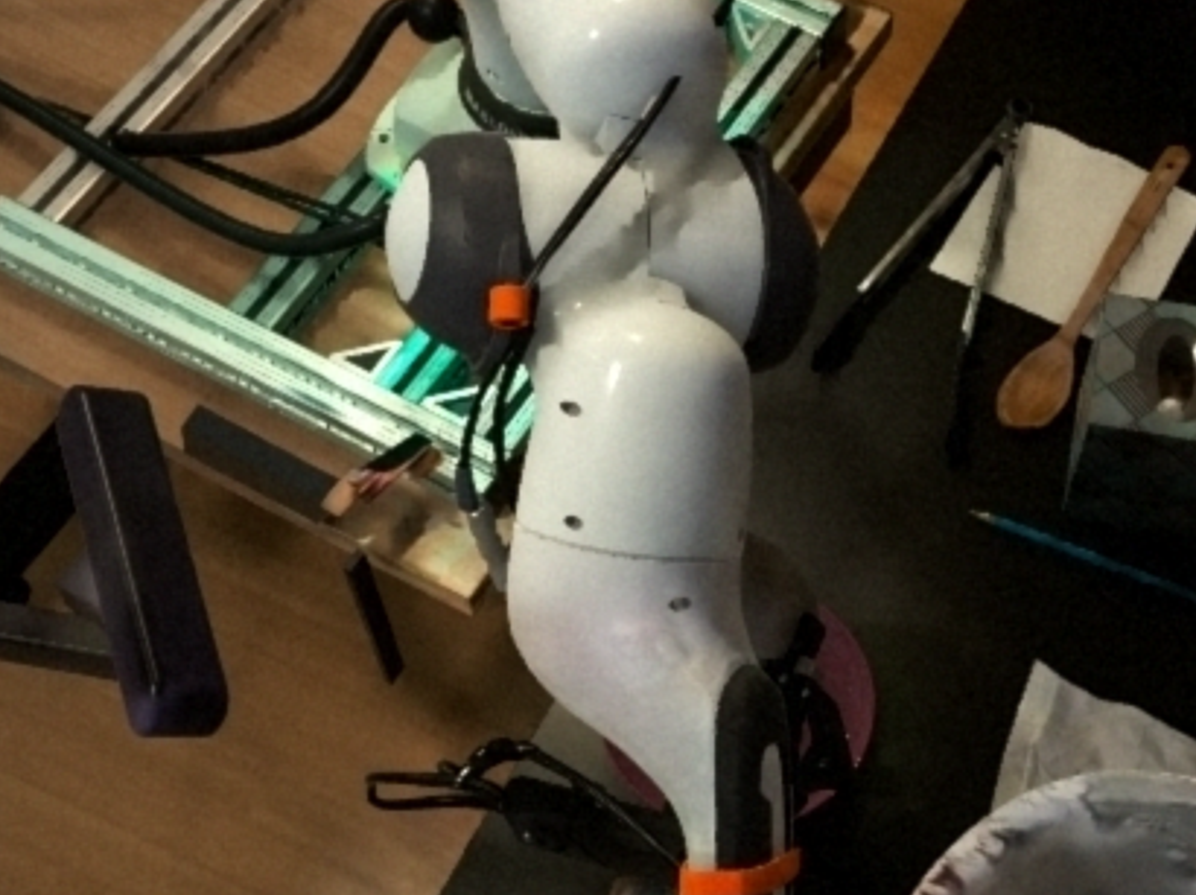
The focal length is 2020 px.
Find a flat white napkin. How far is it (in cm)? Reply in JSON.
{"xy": [1051, 263], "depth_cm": 156.9}
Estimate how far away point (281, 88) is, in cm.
154.8
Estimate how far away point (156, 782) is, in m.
2.080
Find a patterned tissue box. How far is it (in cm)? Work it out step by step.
Pixel: (1142, 365)
Edges: (1146, 529), (1184, 303)
Apparent span = √((1184 − 1146)² + (529 − 303)²) = 229 px
Actual span ≈ 16.6 cm
Depth = focal length × actual span ÷ apparent span = 2020 × 16.6 ÷ 229 = 146.4 cm
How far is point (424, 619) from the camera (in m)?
2.181
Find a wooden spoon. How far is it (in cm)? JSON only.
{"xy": [1039, 400], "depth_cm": 150.8}
